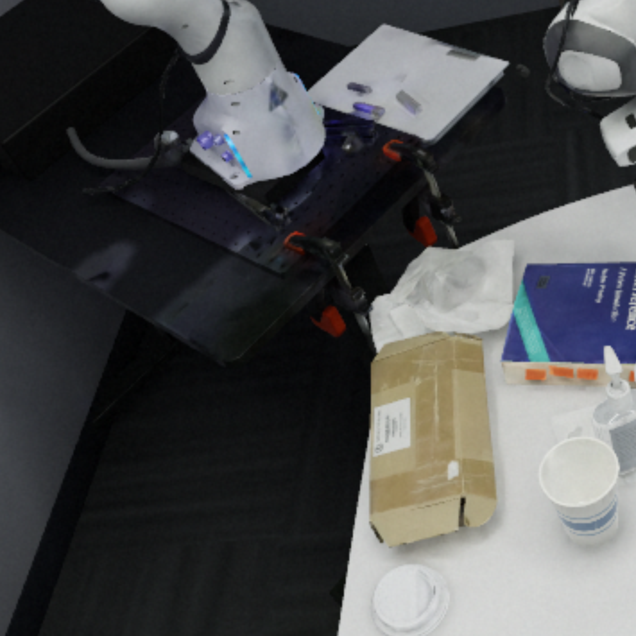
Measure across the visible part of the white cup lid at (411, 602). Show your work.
Physical span ≈ 9.0 cm
Endpoints: (370, 602), (449, 602)
Apparent span = 449 - 370 = 79 px
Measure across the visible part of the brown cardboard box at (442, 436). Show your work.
Physical span ≈ 15.2 cm
Endpoints: (370, 443), (490, 432)
Apparent span = √((490 - 370)² + (443 - 432)²) = 121 px
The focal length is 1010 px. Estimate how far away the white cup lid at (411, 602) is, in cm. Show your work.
Distance from the camera = focal length × physical span / apparent span = 1010 × 9.0 / 79 = 115.1 cm
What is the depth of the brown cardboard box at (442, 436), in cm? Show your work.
Distance from the camera = focal length × physical span / apparent span = 1010 × 15.2 / 121 = 126.9 cm
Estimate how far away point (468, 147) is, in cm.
288.3
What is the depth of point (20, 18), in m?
1.932
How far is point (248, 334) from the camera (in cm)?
132.7
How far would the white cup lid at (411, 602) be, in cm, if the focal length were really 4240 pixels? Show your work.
Distance from the camera = focal length × physical span / apparent span = 4240 × 9.0 / 79 = 483.0 cm
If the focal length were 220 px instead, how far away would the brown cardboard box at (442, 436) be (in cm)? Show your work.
Distance from the camera = focal length × physical span / apparent span = 220 × 15.2 / 121 = 27.6 cm
